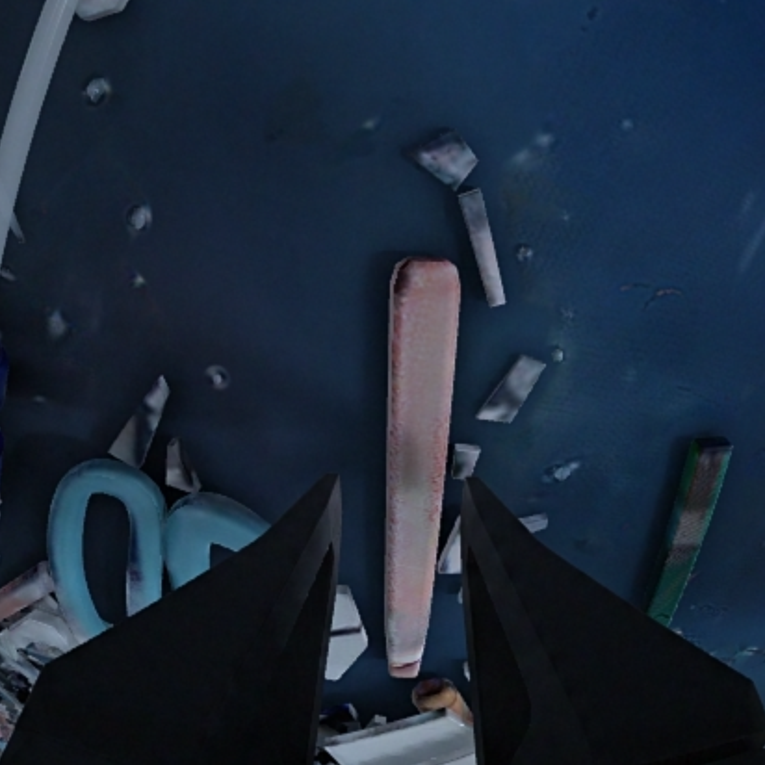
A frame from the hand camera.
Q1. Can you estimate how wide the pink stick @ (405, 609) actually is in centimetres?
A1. 1.4 cm

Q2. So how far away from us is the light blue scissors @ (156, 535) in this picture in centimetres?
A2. 13.0 cm

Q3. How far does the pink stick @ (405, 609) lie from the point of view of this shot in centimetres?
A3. 13.7 cm

